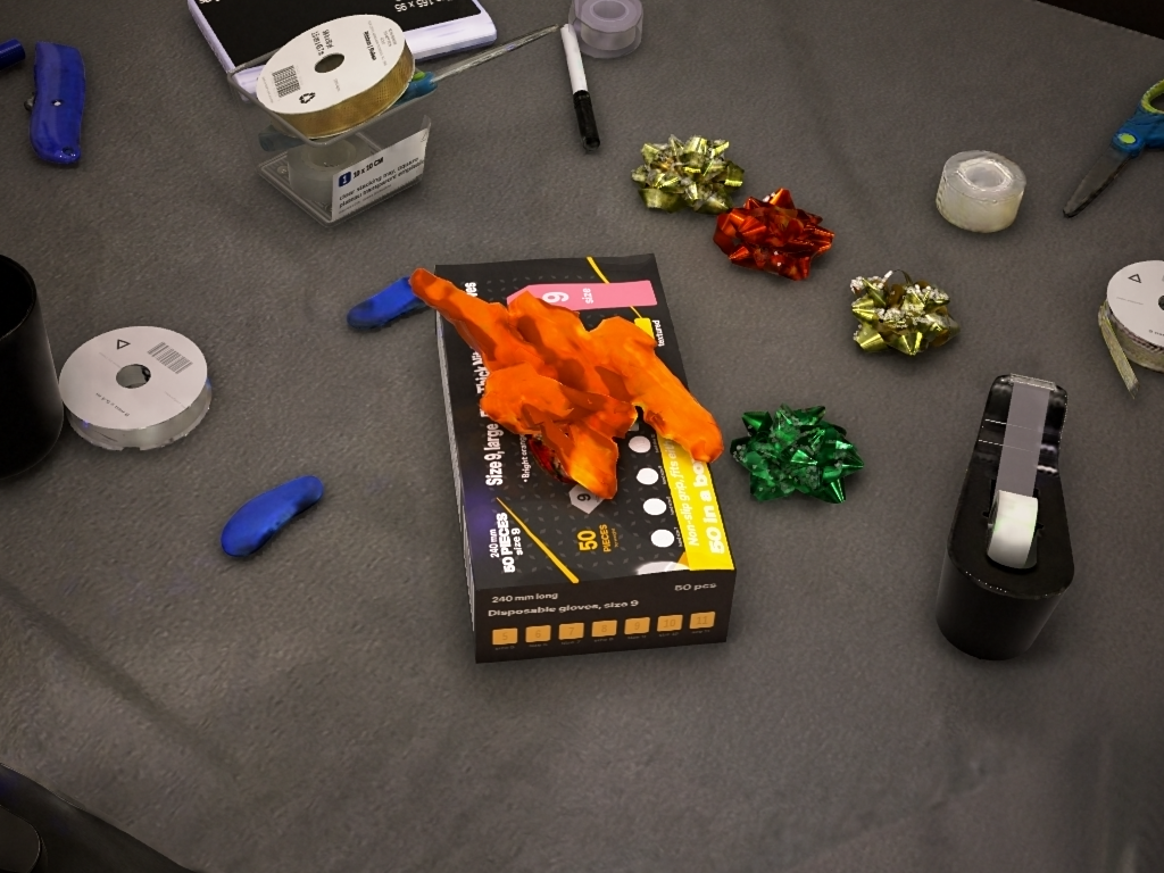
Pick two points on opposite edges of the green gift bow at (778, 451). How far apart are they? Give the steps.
Actual span ≈ 7.2 cm
Opposite edges: (729, 450), (858, 454)
Span in the image = √((858 − 729)² + (454 − 450)²) = 129 px
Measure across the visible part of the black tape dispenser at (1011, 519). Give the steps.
Actual span ≈ 5.9 cm
Opposite edges: (956, 508), (1069, 531)
Span in the image = √((1069 − 956)² + (531 − 508)²) = 115 px
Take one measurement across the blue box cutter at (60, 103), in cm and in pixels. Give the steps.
Actual span ≈ 4.0 cm
Opposite edges: (25, 100), (84, 105)
Span in the image = √((84 − 25)² + (105 − 100)²) = 59 px
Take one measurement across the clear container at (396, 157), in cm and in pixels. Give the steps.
Actual span ≈ 12.1 cm
Opposite edges: (239, 118), (423, 169)
Span in the image = √((423 − 239)² + (169 − 118)²) = 191 px
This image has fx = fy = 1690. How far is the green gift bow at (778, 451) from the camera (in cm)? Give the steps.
Depth = focal length × actual span ÷ span in the image = 1690 × 7.2 ÷ 129 = 94.3 cm
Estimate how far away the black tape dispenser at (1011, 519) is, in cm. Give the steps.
Depth = focal length × actual span ÷ span in the image = 1690 × 5.9 ÷ 115 = 86.7 cm
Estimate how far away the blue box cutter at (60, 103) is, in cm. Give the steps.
Depth = focal length × actual span ÷ span in the image = 1690 × 4.0 ÷ 59 = 114.6 cm
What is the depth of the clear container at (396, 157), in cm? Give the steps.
Depth = focal length × actual span ÷ span in the image = 1690 × 12.1 ÷ 191 = 107.1 cm
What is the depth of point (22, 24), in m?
1.227
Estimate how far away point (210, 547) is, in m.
0.905
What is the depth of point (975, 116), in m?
1.206
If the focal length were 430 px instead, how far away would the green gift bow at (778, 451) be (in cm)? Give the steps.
Depth = focal length × actual span ÷ span in the image = 430 × 7.2 ÷ 129 = 24.0 cm
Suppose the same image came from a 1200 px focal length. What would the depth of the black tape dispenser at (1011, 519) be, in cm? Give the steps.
Depth = focal length × actual span ÷ span in the image = 1200 × 5.9 ÷ 115 = 61.6 cm
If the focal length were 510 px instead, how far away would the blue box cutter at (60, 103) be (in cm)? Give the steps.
Depth = focal length × actual span ÷ span in the image = 510 × 4.0 ÷ 59 = 34.6 cm
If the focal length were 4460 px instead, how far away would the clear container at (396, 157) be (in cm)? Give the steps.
Depth = focal length × actual span ÷ span in the image = 4460 × 12.1 ÷ 191 = 282.5 cm
